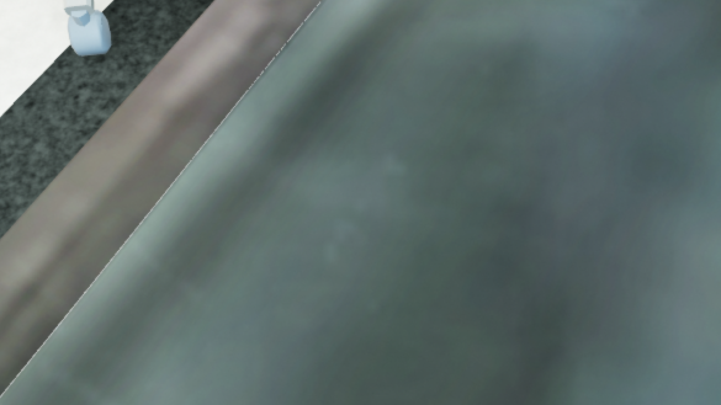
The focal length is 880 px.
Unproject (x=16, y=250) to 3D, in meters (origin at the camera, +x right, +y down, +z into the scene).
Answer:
(-0.090, 0.013, 0.235)

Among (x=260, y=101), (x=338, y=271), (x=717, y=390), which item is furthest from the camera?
(x=260, y=101)

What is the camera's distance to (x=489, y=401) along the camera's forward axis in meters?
0.207

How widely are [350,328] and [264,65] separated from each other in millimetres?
88

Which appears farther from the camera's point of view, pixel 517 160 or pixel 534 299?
pixel 517 160

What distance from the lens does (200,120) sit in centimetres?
25.4

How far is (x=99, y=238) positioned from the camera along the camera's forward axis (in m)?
0.235

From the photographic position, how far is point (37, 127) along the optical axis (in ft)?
3.948

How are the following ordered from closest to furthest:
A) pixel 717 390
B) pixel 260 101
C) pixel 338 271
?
pixel 717 390
pixel 338 271
pixel 260 101

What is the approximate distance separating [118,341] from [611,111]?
0.147m

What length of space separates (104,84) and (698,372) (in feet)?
3.723

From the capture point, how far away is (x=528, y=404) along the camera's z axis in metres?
0.206

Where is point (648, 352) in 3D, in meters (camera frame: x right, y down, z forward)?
(0.070, 0.037, 0.211)

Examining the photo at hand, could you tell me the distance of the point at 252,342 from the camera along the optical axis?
217 millimetres

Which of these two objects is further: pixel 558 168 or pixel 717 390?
pixel 558 168

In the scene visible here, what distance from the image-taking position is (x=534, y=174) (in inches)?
9.39

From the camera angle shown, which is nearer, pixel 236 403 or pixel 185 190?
pixel 236 403

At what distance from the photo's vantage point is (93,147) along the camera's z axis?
0.251 m

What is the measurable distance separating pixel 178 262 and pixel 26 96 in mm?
1094

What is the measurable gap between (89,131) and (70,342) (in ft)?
3.374

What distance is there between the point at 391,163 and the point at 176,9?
112.8 centimetres

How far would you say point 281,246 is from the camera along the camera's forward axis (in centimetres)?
23.1

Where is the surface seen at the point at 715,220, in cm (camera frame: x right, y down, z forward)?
(9.4, 0.5, 22.9)
